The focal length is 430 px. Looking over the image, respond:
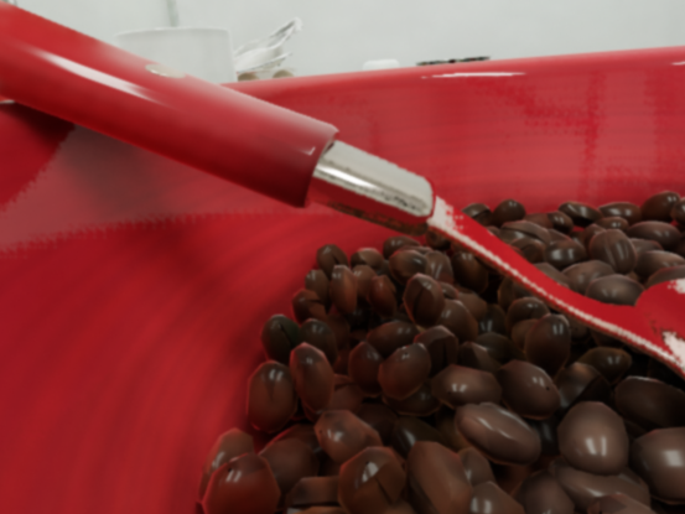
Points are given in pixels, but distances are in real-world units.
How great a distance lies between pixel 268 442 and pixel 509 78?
10.4 cm

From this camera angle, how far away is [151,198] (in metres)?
0.067

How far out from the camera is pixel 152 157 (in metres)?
0.069

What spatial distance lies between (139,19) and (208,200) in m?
1.026

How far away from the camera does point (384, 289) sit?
85 millimetres

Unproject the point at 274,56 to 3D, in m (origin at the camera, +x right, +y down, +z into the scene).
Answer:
(-0.101, -0.300, 0.611)

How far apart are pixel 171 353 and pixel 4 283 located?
0.025 m

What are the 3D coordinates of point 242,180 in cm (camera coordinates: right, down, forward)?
(-1.1, -0.9, 4.8)

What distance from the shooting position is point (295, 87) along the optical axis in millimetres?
99

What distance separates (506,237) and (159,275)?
0.235 feet

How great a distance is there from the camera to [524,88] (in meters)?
0.111

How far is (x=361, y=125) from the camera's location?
107 mm

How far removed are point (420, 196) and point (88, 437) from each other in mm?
40

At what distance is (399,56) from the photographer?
77.0cm

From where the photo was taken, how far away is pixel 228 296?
7.7cm

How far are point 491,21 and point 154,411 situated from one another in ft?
2.732

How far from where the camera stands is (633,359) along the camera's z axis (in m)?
0.071

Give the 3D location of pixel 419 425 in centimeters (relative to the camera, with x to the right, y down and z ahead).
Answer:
(1.1, 2.4, 6.7)
